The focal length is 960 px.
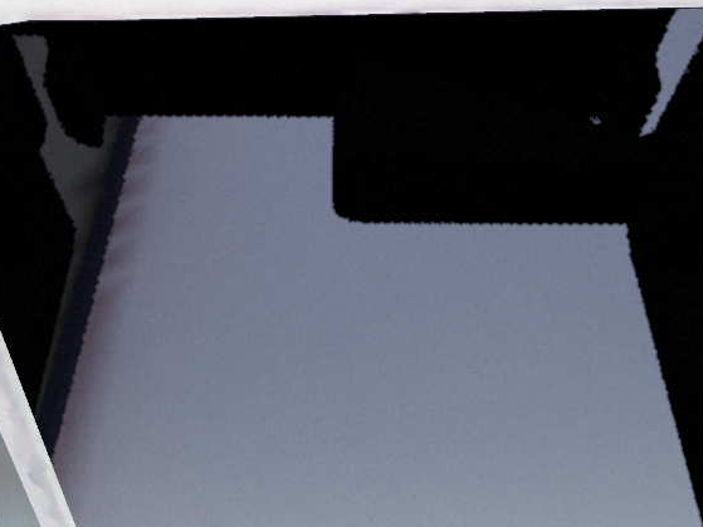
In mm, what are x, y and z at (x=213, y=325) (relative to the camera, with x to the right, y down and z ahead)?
(-11, 5, 80)

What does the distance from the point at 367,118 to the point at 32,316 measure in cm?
3.4

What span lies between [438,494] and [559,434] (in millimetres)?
15

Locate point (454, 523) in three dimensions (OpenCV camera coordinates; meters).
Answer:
(0.011, 0.028, 0.102)

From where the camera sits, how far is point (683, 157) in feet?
0.22

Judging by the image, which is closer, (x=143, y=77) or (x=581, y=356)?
(x=143, y=77)

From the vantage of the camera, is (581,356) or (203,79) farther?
(581,356)

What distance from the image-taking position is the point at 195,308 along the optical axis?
0.08 metres

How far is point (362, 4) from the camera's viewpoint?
0.193ft

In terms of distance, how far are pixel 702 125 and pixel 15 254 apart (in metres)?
0.05

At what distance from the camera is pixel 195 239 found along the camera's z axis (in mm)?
73

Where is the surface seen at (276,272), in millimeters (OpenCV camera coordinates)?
(-6, 1, 75)

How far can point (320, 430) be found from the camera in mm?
90

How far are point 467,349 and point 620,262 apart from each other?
0.050 ft

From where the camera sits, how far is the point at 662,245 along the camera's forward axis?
0.07 meters

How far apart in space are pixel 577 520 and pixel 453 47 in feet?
0.20

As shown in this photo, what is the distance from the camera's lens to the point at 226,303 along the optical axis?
0.255 feet

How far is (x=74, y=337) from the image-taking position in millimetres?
81

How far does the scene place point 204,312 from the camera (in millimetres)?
78
